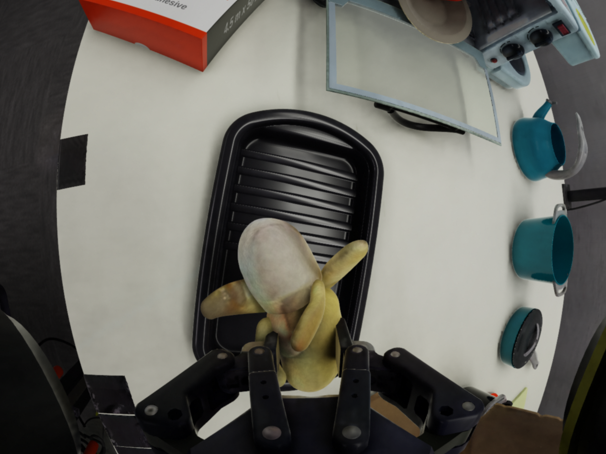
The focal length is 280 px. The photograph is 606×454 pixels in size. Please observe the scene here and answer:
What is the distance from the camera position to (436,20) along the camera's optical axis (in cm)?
26.8

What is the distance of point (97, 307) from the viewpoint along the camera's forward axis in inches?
8.10

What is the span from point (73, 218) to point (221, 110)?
17.6 centimetres

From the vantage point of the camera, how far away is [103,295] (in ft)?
0.683

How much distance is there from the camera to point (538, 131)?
0.329 metres

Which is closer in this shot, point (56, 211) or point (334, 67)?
point (334, 67)

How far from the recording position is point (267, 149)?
0.253 meters

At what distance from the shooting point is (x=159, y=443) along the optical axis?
0.074 metres

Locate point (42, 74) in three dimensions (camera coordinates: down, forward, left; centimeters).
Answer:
(-68.2, 71.8, 116.4)

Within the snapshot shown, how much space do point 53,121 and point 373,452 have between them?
4.441 ft

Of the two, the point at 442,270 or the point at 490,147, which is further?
the point at 490,147

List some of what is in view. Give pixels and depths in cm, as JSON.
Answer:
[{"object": "teal pot", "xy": [535, 241], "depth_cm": 32.1}, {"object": "teal kettle", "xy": [534, 162], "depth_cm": 34.7}]

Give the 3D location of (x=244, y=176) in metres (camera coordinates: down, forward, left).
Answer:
(-0.046, 0.247, 0.053)

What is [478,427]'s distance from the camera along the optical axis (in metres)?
0.196

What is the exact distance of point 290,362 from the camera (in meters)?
0.154

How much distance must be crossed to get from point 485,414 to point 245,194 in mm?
320

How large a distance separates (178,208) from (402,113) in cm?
26.9

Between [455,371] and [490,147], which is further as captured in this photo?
[490,147]
